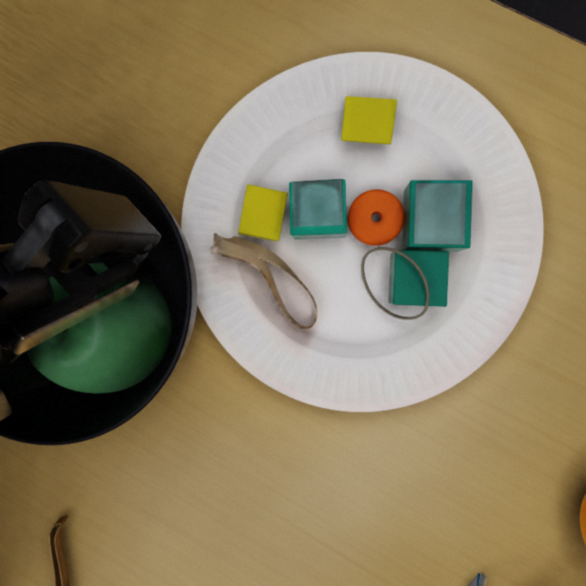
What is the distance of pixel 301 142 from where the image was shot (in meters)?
0.299

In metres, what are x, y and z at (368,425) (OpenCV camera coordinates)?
(0.051, 0.089, 0.299)

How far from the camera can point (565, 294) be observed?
286mm

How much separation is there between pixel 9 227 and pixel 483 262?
311mm

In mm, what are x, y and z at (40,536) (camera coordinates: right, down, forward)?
(-184, 178, 324)

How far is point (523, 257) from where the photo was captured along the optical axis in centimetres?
27.2

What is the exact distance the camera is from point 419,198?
266 mm

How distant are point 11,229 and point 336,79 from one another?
0.774 ft

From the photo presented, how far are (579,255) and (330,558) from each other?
0.855 feet

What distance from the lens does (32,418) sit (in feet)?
0.886

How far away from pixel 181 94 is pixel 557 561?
15.76 inches

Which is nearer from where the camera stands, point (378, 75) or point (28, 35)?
point (378, 75)

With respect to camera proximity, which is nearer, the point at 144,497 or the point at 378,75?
the point at 378,75

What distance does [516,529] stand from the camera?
0.291m

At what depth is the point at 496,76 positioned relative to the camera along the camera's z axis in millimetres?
289

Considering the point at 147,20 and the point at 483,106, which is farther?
the point at 147,20

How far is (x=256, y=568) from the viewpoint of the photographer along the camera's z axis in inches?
12.13
